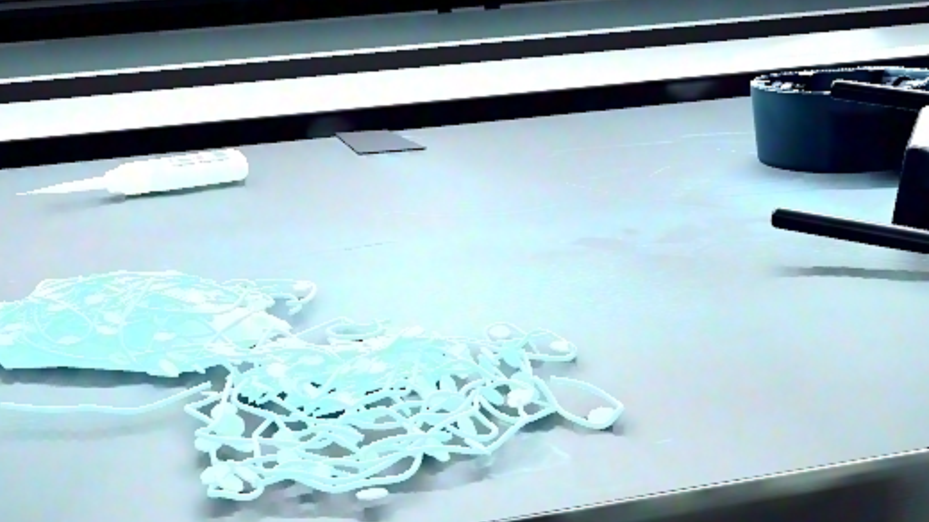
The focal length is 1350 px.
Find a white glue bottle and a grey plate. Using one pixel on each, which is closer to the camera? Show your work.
White glue bottle: pixel (195, 165), depth ≈ 102.8 cm
Grey plate: pixel (368, 138), depth ≈ 120.0 cm
Compare the depths: 102.8 < 120.0
Closer to the camera: white glue bottle
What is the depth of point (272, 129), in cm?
122.4
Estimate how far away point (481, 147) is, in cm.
114.1
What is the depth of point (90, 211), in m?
0.97
